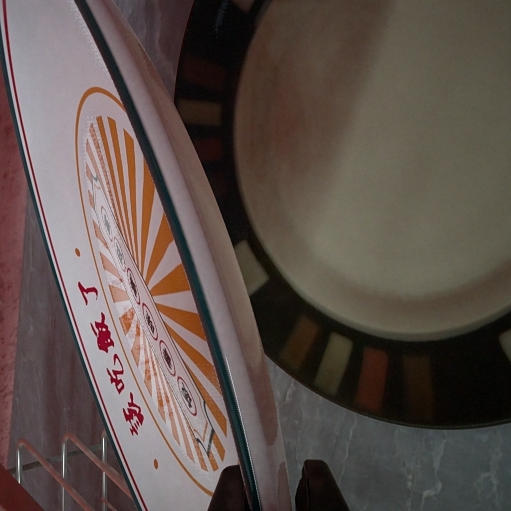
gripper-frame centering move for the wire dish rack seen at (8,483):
13.4 cm to the left / 17.2 cm down
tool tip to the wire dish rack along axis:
13.4 cm
